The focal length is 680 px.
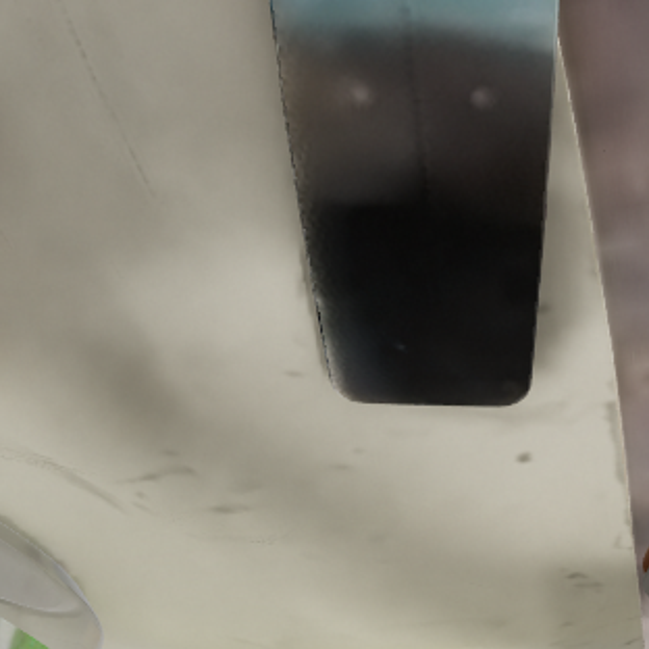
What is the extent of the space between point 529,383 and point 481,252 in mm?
37

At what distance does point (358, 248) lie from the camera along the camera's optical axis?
12.6cm

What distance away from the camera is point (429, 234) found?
0.121 m

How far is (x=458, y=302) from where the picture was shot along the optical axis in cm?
13.0

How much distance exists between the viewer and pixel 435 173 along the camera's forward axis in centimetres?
11.2

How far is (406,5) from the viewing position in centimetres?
9.4

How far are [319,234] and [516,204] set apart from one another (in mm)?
37

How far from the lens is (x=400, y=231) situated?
0.122 m

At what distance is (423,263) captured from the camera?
0.126m

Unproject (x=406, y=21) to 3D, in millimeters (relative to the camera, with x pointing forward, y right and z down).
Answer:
(95, 11, -46)

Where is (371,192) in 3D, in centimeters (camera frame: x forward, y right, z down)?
(11.7, 0.8, -2.3)

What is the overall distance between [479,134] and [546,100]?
1.2 cm

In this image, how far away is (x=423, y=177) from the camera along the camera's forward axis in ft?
0.372

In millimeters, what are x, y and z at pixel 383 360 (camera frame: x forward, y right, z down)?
(145, 13, 8)

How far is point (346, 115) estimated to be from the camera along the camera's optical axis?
4.26 inches
